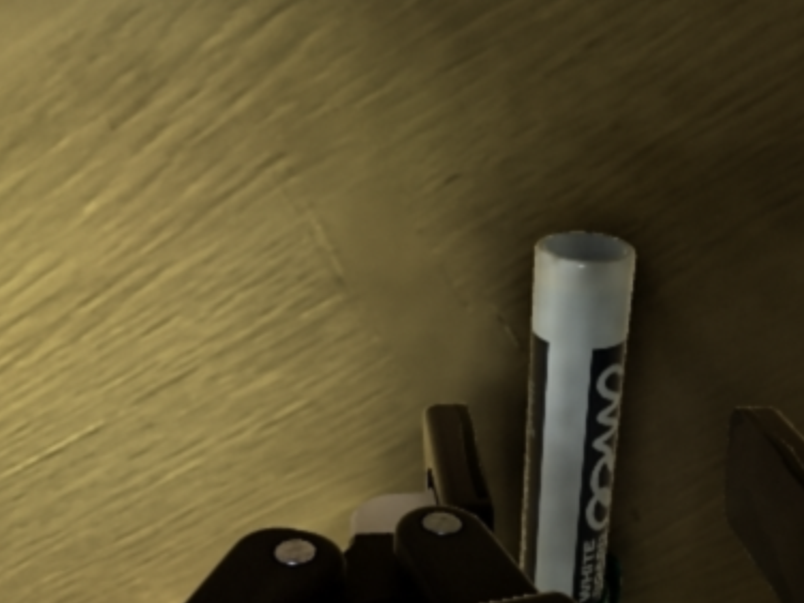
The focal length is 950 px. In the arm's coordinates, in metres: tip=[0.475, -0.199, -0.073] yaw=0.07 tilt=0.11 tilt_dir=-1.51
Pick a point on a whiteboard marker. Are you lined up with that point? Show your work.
Whiteboard marker: at (580, 351)
Spot straight below the gripper: (577, 412)
Offset right in the image ~ 0.000 m
Offset up in the image ~ 0.013 m
Image right, in the arm's axes = (cos(yaw), sin(yaw)) = (cos(0.07), sin(0.07)) = (0.998, 0.070)
Image up, in the arm's axes = (-sin(yaw), cos(yaw)) = (-0.070, 0.998)
Move = offset right * image right + offset up * image up = 0.000 * (0.998, 0.070) + 0.013 * (-0.070, 0.998) = (-0.001, 0.013) m
Target = tip + move = (0.475, -0.199) + (-0.001, 0.013) = (0.474, -0.186) m
Length of the move = sqrt((-0.001)**2 + 0.013**2) = 0.013 m
Lined up (within 0.02 m)? 0.013 < 0.02, so yes
